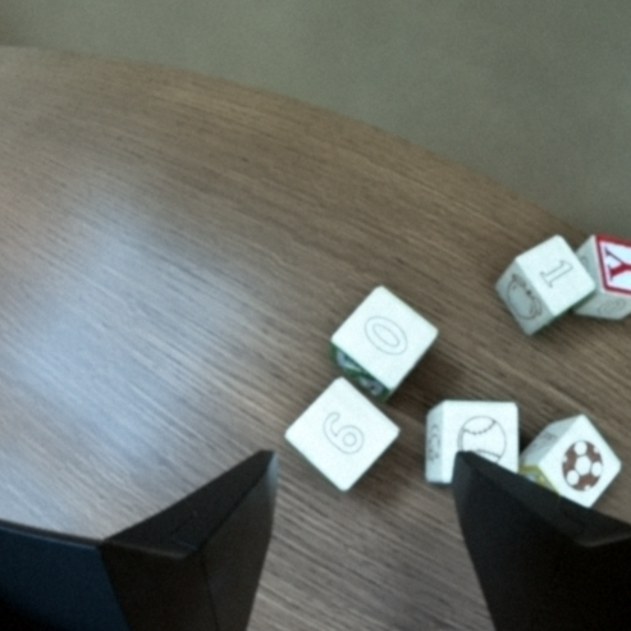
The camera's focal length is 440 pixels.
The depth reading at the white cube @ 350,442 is 147 millimeters.
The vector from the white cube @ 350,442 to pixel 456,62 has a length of 170 millimeters.
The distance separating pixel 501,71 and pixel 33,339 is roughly 260 millimeters.
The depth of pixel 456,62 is 169 millimeters.
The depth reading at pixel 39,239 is 220 millimeters.
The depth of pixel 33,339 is 198 millimeters.
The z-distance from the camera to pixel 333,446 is 146 millimeters.
